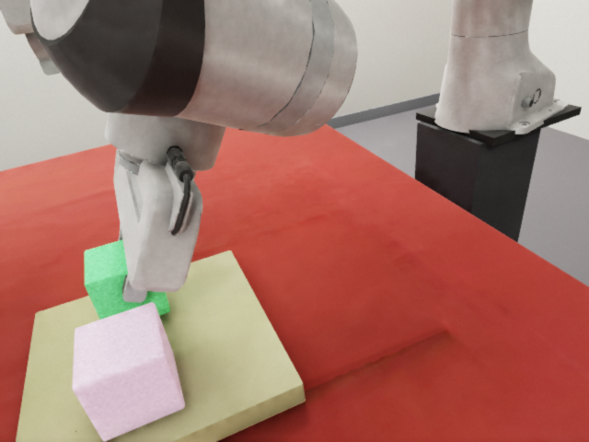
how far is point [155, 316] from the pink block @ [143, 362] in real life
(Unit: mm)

42 mm.

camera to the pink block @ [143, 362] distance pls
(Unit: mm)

276 mm.

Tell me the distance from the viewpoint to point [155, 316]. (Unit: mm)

312 mm.

